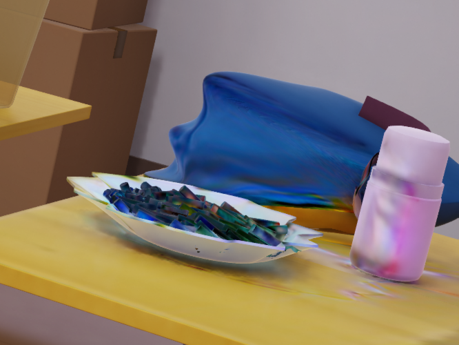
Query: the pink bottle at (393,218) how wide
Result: 0.06 metres
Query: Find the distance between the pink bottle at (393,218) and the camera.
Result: 1.40 metres
